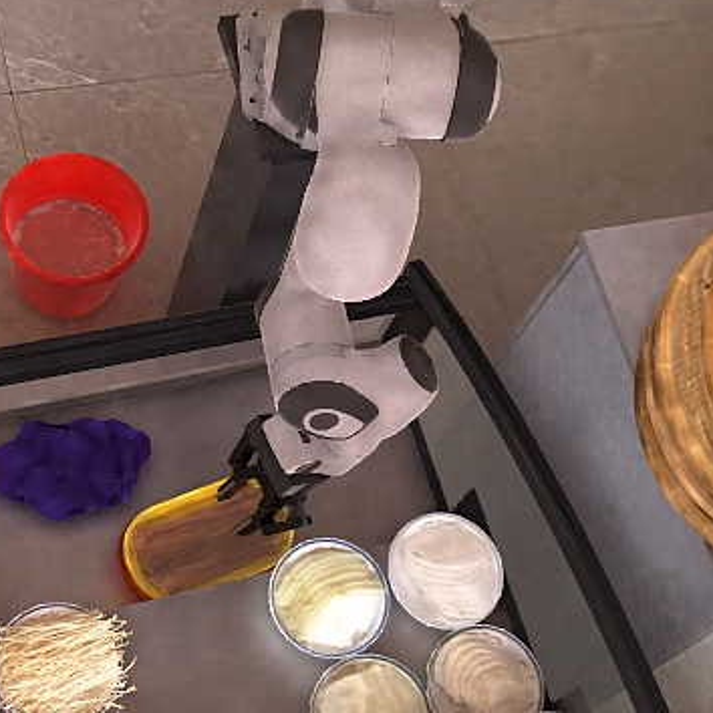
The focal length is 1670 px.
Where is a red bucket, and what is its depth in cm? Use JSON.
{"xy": [61, 240], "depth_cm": 280.8}
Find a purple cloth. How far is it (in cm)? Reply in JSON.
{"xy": [33, 468], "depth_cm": 197.8}
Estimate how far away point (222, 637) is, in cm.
186.4
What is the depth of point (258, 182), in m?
2.14
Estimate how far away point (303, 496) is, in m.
1.92
